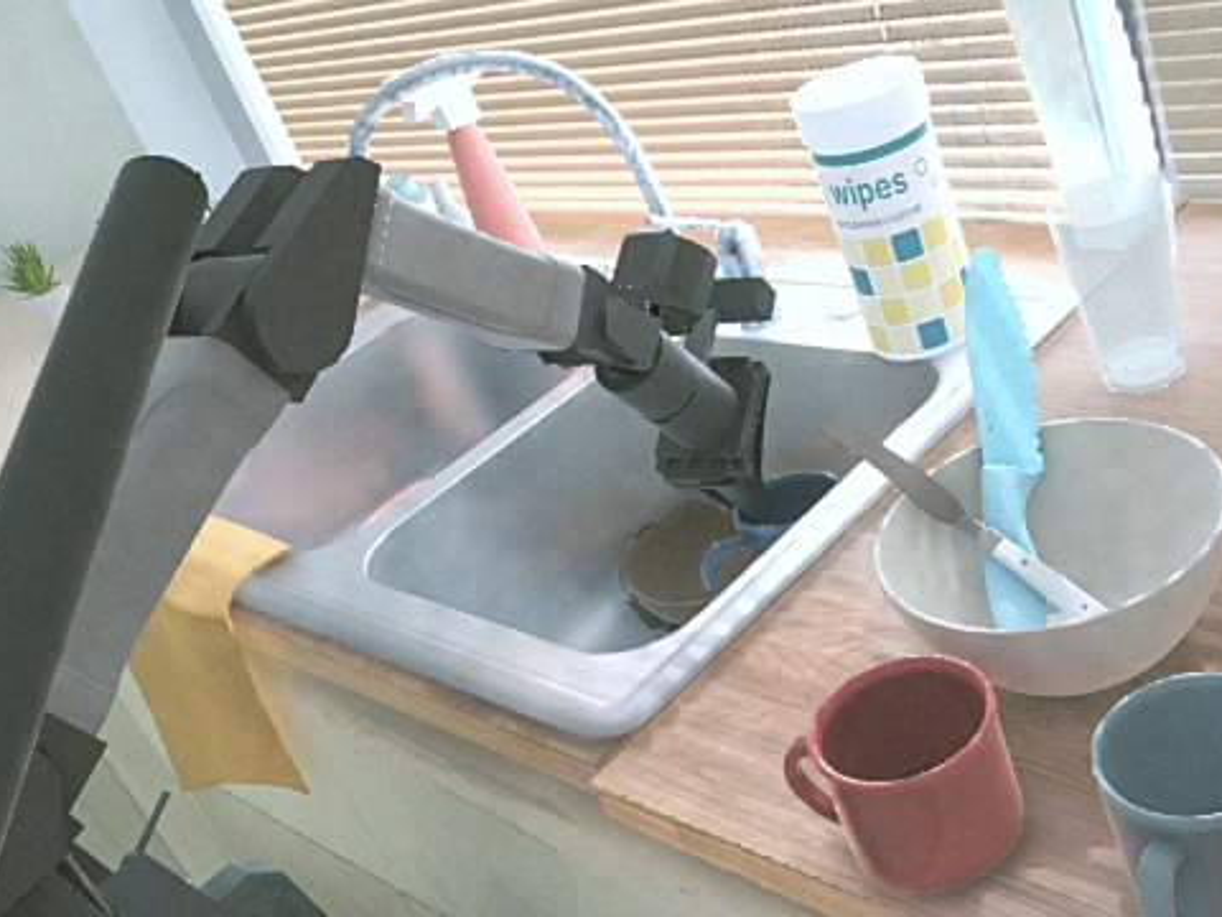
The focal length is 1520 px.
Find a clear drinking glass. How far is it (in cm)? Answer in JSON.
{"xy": [1126, 291], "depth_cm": 101.5}
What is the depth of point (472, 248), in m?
0.90
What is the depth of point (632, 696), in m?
0.92
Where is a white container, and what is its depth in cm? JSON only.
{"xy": [915, 306], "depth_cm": 116.1}
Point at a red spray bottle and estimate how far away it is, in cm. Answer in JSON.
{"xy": [479, 169], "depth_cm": 148.0}
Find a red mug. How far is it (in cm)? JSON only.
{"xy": [892, 732], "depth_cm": 78.3}
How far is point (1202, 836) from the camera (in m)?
0.61
